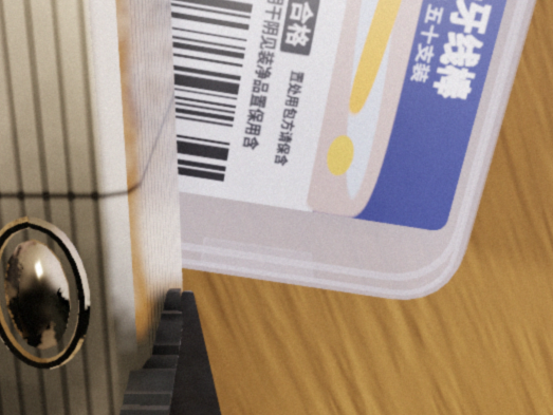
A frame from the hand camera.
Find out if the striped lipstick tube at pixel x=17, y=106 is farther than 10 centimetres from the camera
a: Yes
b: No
b
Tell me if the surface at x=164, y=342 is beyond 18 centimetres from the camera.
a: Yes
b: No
b
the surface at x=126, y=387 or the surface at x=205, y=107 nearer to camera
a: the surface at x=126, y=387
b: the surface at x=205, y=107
a
